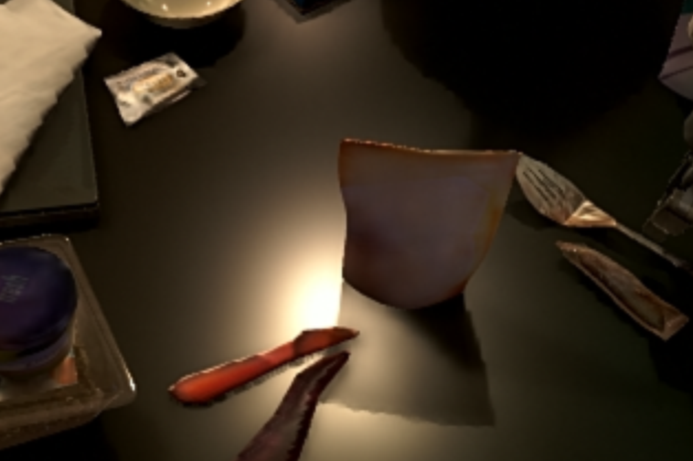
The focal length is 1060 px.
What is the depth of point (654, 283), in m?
1.008
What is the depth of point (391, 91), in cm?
118.5
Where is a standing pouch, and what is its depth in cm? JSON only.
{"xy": [429, 250], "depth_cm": 91.6}
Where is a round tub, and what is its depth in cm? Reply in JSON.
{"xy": [49, 356], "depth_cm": 83.3}
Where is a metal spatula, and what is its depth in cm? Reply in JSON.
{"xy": [570, 204], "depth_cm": 106.6}
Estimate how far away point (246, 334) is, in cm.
95.3
